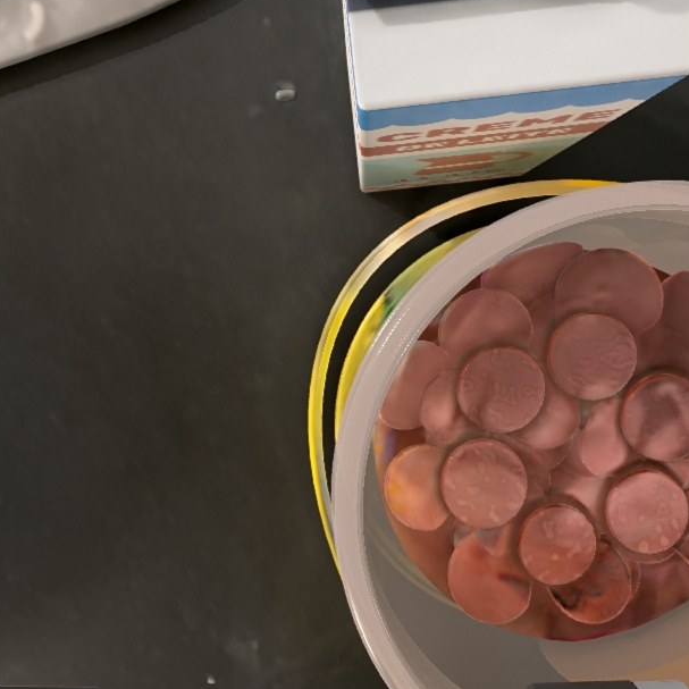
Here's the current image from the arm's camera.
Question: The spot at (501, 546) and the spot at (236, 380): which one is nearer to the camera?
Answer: spot at (501, 546)

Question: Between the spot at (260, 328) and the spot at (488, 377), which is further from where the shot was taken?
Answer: spot at (260, 328)

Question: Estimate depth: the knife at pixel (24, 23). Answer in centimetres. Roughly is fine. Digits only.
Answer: 39

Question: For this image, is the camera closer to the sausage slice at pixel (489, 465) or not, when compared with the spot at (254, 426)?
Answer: yes

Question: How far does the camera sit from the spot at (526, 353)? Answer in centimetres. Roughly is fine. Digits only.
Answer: 34

